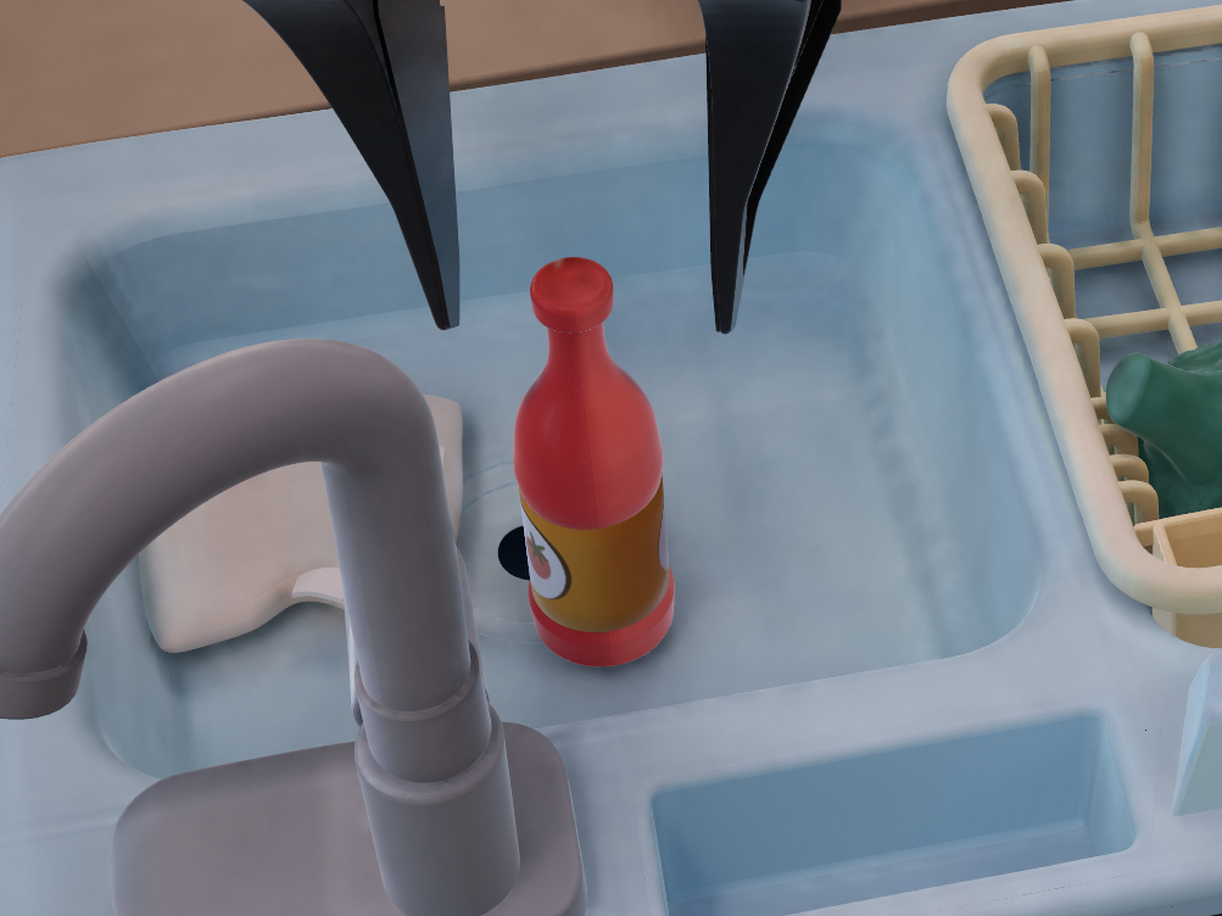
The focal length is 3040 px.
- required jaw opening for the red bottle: 32 millimetres.
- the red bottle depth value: 660 millimetres.
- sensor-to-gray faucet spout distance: 453 millimetres.
